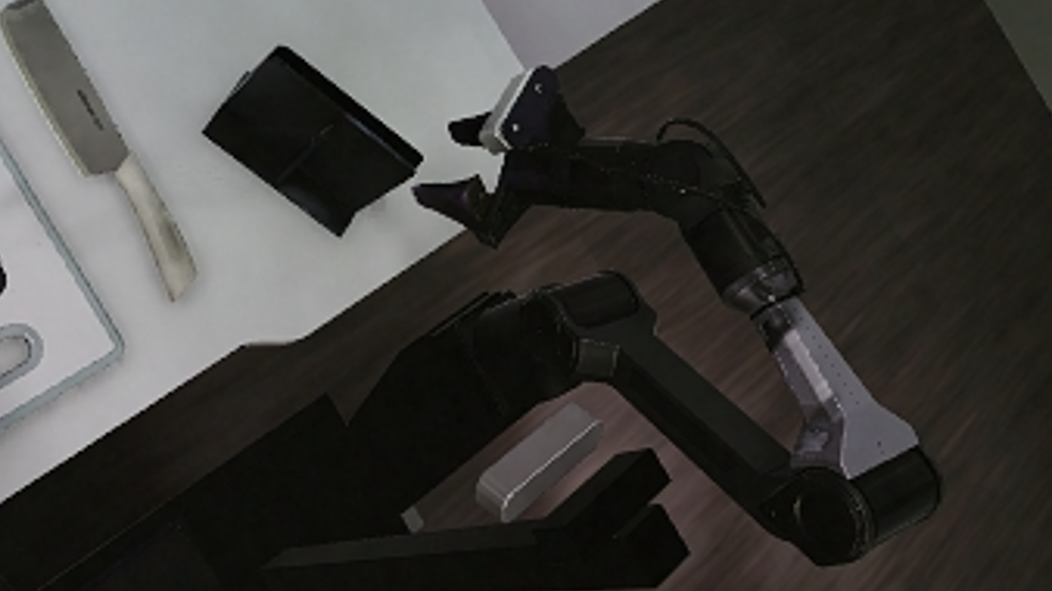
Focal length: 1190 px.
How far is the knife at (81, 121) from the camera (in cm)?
100.9
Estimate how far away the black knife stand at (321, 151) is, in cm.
105.9
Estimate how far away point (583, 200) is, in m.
0.918
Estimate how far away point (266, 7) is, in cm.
114.1
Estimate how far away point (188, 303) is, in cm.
101.6
